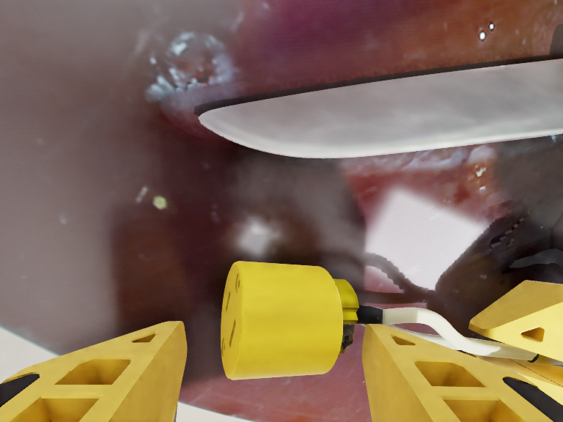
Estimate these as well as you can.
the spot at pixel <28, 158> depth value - 7.8 cm
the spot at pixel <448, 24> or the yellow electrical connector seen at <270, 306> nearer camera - The yellow electrical connector seen at <270, 306>
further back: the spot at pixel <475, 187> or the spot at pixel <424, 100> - The spot at pixel <475, 187>
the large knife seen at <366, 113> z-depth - 8.6 cm
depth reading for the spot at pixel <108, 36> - 7.6 cm
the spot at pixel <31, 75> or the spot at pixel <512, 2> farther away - The spot at pixel <512, 2>
